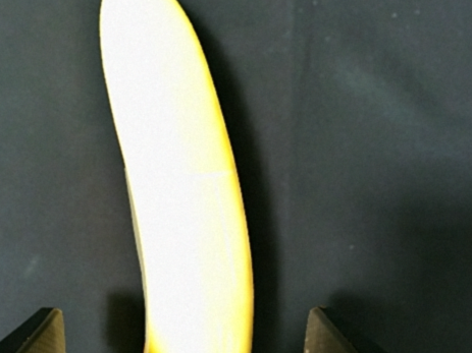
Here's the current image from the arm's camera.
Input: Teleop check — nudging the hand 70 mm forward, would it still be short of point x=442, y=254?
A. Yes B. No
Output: B. No
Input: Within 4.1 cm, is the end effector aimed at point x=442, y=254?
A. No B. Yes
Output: A. No
